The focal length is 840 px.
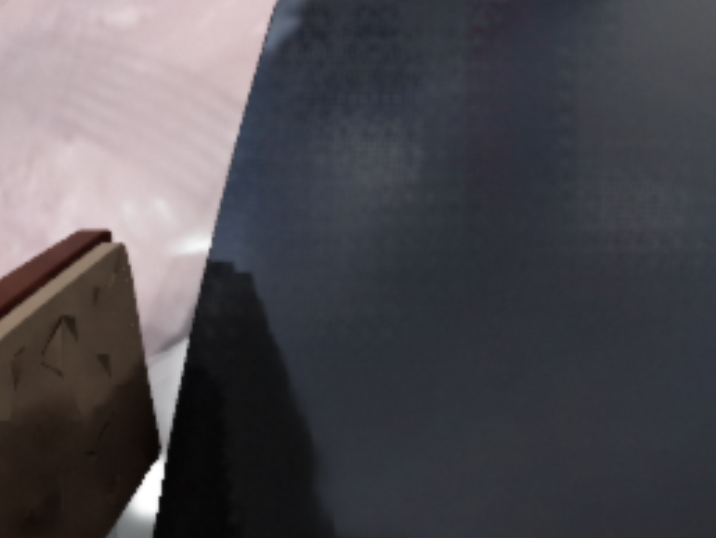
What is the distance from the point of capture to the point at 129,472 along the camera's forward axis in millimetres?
73

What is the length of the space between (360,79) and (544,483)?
0.054 meters

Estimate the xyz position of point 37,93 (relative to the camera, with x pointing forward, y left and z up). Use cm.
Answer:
(20.5, 8.4, 4.5)

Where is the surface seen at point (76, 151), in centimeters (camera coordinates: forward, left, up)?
(19.6, 6.9, 2.8)

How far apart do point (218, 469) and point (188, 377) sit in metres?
0.010

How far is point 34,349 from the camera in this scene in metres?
0.059

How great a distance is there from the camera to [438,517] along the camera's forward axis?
71 mm

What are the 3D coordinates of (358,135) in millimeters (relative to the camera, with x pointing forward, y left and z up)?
(96, 0, 15)

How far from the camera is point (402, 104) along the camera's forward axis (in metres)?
0.097

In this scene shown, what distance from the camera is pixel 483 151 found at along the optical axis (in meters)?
0.091

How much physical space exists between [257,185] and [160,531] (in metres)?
0.040

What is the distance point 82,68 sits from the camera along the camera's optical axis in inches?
7.91

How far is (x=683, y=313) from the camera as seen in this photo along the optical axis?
0.077m

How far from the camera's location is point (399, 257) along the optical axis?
0.281ft

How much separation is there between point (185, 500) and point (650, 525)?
0.042 m

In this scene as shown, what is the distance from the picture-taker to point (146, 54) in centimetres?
19.6
